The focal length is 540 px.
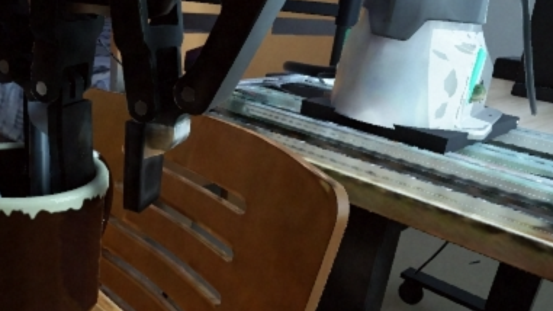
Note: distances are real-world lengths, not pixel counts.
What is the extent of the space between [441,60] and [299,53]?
1.635 meters

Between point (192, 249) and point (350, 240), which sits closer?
point (192, 249)

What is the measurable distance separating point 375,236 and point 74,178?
1.339 feet

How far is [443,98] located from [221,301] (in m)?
0.301

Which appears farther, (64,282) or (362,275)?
(362,275)

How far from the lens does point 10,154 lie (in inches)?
9.63

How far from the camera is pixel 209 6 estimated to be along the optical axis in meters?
1.761

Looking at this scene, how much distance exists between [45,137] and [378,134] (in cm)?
38.9

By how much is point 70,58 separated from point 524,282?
5.140ft

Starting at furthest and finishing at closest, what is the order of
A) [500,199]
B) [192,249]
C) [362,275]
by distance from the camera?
[362,275] → [500,199] → [192,249]

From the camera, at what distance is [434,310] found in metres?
1.757

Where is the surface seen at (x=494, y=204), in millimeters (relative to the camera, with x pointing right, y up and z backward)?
(182, -43, -486)

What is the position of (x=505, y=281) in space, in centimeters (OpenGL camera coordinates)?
(62.2, -35.0, -156.0)

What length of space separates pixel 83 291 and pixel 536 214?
1.281ft

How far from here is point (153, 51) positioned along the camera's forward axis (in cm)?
18.7

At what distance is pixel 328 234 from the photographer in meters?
0.329

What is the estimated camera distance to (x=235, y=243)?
1.365 ft

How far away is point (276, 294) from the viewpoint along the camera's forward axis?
1.196ft

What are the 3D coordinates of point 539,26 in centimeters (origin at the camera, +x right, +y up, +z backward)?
(49.1, 23.9, -112.9)

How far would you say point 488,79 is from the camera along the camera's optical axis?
0.656 metres

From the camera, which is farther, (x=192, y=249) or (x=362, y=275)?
(x=362, y=275)

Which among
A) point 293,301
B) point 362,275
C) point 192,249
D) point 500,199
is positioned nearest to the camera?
point 293,301

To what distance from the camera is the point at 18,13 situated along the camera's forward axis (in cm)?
21.2
